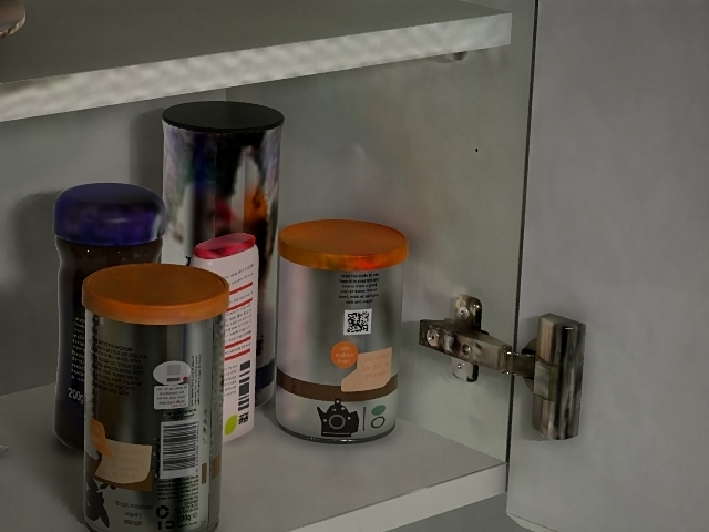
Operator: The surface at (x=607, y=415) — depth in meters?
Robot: 1.33
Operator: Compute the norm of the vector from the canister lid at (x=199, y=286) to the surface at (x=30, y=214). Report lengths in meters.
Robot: 0.23
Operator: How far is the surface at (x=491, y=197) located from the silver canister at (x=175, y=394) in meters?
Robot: 0.24
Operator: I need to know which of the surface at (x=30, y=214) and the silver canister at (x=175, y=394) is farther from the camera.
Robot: surface at (x=30, y=214)
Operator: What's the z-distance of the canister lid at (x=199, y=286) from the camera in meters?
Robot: 1.25
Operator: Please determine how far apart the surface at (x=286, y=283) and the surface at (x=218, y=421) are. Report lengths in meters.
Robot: 0.16
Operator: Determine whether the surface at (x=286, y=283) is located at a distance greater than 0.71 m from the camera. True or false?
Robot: True
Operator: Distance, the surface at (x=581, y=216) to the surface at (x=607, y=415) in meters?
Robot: 0.11
